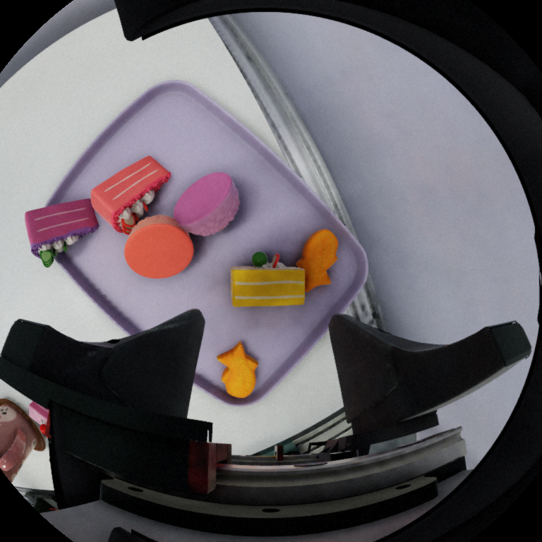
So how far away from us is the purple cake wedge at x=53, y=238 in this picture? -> 0.134 meters
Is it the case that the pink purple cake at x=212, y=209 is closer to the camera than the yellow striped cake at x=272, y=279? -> yes
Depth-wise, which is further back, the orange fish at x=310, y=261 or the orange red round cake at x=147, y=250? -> the orange fish
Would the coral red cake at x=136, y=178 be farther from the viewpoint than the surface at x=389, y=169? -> no
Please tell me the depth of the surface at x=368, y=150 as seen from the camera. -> 0.206 meters
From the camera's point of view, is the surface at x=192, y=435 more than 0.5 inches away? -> yes
